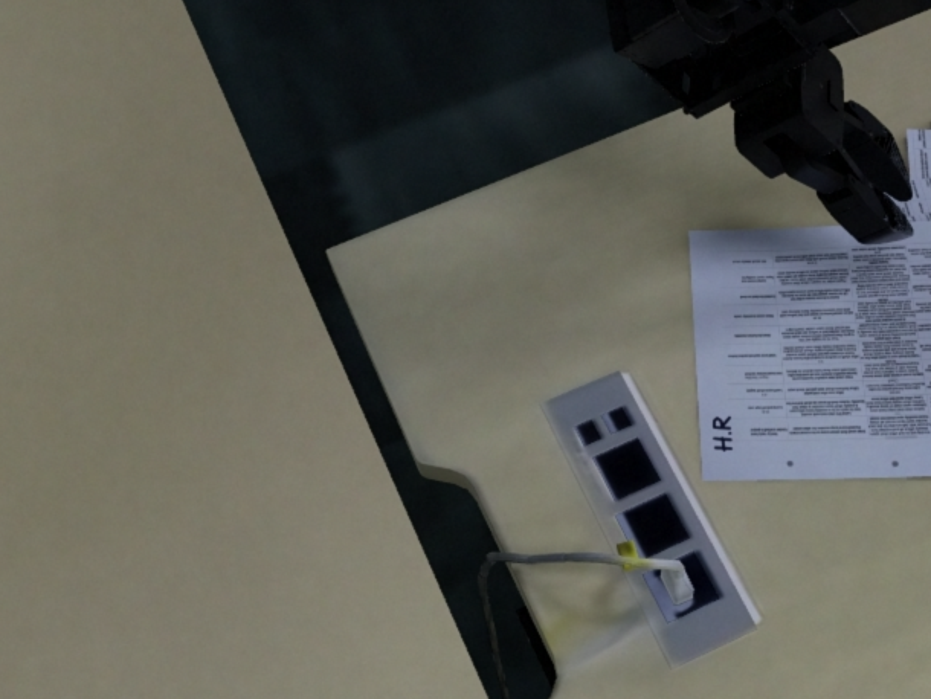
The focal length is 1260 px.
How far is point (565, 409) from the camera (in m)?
0.91
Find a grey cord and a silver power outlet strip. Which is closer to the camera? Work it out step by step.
Grey cord: pixel (492, 638), depth ≈ 101.8 cm
Silver power outlet strip: pixel (658, 502), depth ≈ 87.4 cm
Comparison: 87.4 < 101.8
Answer: silver power outlet strip
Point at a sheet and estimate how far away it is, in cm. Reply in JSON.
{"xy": [893, 362], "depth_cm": 91.6}
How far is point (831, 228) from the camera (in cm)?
97.0
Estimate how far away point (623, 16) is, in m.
0.78
